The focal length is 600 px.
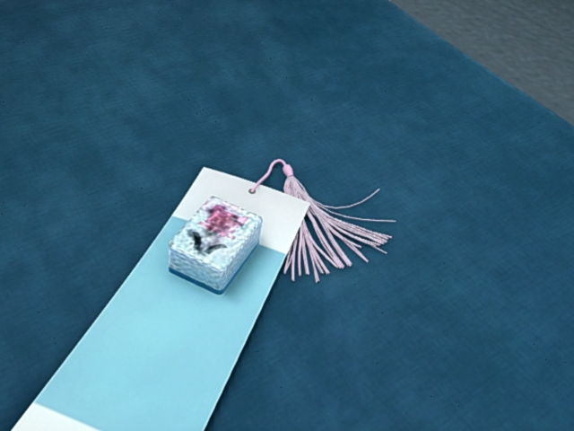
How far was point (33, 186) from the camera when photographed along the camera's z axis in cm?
34.4

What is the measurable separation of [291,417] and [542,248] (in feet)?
0.635

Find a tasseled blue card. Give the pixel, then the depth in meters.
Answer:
(152,356), 0.274 meters

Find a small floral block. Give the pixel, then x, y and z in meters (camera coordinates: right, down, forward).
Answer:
[228, 240], at (-0.030, 0.012, 0.304)

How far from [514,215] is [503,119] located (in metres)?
0.107

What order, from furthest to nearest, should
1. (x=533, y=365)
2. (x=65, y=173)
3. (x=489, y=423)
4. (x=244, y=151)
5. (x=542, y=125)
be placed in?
1. (x=542, y=125)
2. (x=244, y=151)
3. (x=65, y=173)
4. (x=533, y=365)
5. (x=489, y=423)

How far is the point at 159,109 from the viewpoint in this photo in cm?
41.0

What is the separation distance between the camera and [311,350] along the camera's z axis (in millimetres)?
293

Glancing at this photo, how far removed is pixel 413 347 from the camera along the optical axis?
0.302 metres

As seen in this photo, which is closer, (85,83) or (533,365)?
(533,365)

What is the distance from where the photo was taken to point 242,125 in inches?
16.14

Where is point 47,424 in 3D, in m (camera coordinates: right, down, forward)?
(-0.097, 0.084, 0.243)

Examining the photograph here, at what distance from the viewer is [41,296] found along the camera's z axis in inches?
11.56

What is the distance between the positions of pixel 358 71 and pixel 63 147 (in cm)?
23.3

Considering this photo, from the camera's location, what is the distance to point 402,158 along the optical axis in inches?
16.06

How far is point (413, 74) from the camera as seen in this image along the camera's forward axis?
487 mm

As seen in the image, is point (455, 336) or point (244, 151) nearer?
point (455, 336)

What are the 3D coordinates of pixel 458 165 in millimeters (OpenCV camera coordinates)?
(117, -34, 411)

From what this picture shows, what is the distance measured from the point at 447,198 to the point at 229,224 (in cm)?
15.2
